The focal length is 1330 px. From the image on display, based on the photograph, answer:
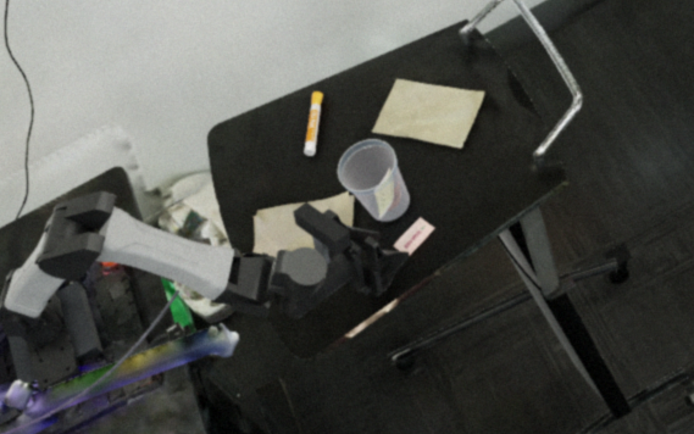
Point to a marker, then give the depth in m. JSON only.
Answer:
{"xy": [315, 116], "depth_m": 2.199}

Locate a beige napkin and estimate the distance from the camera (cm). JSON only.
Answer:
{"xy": [429, 110], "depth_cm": 214.0}

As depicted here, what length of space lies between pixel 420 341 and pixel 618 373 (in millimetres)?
436

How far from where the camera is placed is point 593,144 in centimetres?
318.2

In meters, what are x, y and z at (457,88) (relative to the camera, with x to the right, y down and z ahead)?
(0.179, -0.207, 2.146)

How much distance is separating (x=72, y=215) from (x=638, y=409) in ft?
4.807

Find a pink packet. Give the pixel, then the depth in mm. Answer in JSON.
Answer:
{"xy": [411, 234], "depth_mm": 2028}

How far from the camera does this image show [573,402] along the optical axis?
2.873 meters

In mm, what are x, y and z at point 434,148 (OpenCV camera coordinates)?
(138, -109, 2101)

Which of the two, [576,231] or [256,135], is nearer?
[256,135]

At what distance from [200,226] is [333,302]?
1320mm

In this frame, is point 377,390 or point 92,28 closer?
point 92,28

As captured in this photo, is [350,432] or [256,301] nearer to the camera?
[256,301]

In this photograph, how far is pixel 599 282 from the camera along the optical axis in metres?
2.995

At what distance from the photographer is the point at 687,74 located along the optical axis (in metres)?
3.189

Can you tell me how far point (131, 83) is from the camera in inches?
119.04

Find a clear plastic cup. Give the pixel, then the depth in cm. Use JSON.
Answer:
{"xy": [377, 198], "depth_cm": 199.0}

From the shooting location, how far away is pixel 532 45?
11.130 ft

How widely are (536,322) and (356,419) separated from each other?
46.3 centimetres

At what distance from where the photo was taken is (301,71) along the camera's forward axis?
3.190 meters

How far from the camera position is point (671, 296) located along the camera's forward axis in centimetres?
291.8
